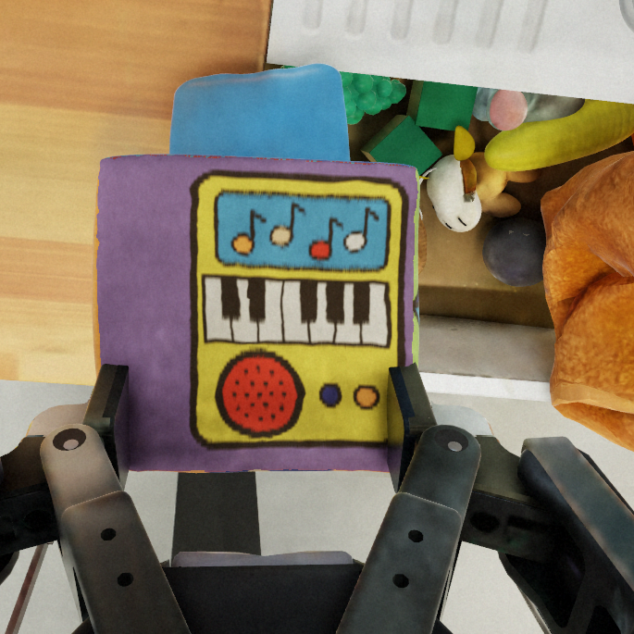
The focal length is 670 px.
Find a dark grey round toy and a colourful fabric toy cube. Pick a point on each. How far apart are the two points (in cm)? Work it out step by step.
Dark grey round toy: at (515, 244), depth ≈ 38.1 cm
Colourful fabric toy cube: at (287, 255), depth ≈ 15.7 cm
Gap across the image ≈ 14.1 cm
Depth gap = 38.1 - 15.7 = 22.4 cm
Total distance = √(gap across the image² + depth gap²) = √(14.1² + 22.4²) = 26.5 cm
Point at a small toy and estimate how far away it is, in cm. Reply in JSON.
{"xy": [450, 191], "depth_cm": 36.8}
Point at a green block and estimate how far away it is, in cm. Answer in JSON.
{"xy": [404, 148], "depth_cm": 37.2}
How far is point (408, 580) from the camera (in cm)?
10.1
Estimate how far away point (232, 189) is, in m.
0.155
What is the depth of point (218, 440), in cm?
16.0
